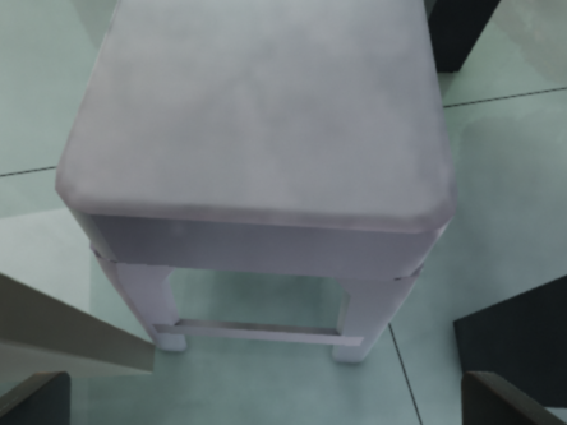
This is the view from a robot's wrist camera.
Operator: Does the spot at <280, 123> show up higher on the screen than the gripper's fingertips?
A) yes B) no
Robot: A
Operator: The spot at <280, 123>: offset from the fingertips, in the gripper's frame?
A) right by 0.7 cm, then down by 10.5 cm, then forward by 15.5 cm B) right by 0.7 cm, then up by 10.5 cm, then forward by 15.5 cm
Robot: B
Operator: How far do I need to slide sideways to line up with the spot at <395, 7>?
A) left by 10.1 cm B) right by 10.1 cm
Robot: B
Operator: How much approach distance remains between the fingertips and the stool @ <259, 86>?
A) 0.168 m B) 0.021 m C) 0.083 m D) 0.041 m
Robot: A
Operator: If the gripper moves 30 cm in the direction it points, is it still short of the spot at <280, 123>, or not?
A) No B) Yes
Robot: A
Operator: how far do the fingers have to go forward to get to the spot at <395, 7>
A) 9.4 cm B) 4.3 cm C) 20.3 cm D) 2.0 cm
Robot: C
